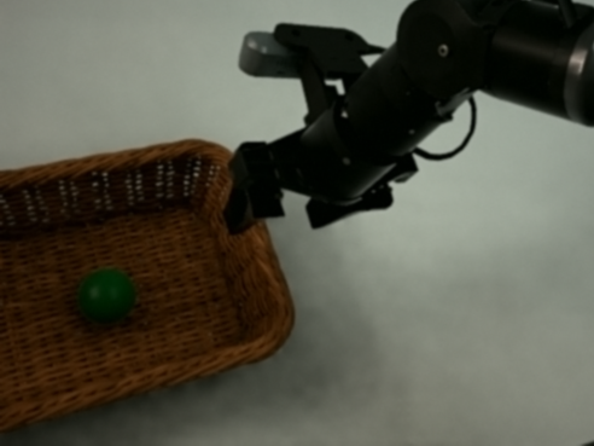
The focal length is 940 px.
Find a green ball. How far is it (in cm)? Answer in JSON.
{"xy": [105, 287], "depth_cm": 69.2}
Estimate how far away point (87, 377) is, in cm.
69.6
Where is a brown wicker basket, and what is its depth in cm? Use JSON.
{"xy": [252, 254], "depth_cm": 74.5}
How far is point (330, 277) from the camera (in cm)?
81.1
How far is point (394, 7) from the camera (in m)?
1.010
